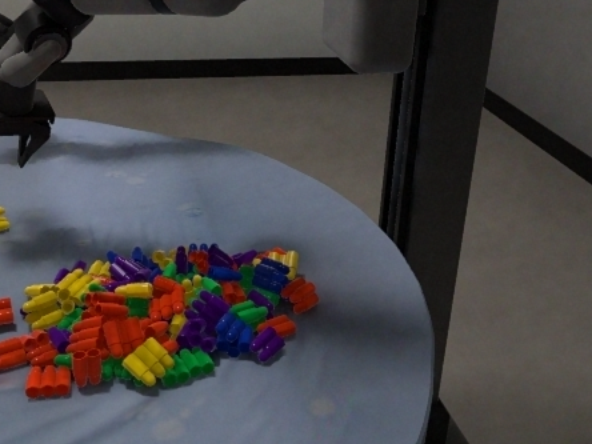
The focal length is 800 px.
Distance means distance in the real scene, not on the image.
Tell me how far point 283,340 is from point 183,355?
4.43 inches

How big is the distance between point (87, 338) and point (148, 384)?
86mm

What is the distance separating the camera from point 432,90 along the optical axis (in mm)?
1171

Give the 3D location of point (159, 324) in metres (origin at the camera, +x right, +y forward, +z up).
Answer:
(-0.148, 0.878, -0.111)

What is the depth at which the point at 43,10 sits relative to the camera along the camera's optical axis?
0.942 metres

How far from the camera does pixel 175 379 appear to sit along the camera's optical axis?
0.850 meters

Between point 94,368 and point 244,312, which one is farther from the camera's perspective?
point 244,312

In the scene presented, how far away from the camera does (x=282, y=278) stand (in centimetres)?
97.3

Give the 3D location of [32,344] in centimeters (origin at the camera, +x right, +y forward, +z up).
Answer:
(-28.6, 88.4, -13.3)

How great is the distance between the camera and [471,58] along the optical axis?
45.83 inches

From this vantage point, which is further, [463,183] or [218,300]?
[463,183]

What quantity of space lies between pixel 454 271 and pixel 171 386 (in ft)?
2.076

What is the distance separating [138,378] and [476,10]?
0.692m

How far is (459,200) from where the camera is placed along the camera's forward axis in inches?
50.22

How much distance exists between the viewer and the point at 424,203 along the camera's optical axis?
1.260 metres

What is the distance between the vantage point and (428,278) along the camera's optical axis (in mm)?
1330

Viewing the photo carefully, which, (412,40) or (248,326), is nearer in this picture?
(248,326)
